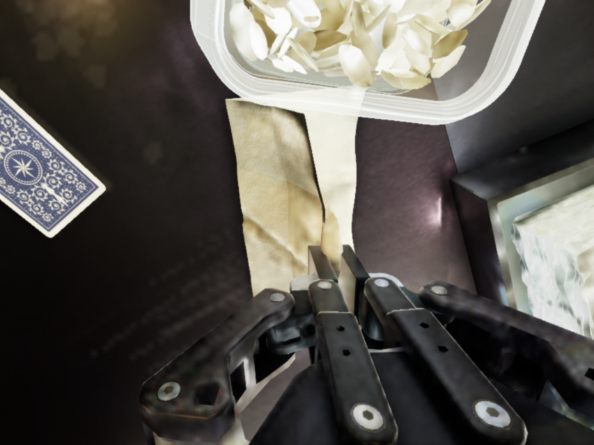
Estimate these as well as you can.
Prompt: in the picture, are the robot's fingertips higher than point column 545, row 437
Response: Yes.

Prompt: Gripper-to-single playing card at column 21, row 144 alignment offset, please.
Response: Left 18.7 cm, up 4.9 cm.

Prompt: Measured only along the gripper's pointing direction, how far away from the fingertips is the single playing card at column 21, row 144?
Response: 7.1 cm.

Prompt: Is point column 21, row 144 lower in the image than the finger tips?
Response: No.

